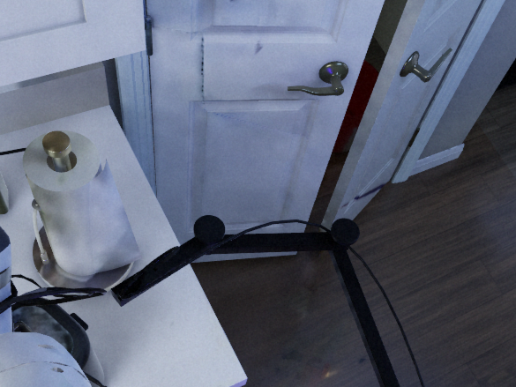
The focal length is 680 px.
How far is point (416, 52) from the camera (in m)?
1.522
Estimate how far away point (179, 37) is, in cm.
131.1
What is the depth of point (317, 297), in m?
2.298
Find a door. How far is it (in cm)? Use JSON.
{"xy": [409, 71], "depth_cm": 153.9}
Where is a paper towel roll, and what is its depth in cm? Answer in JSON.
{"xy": [68, 215], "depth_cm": 100.1}
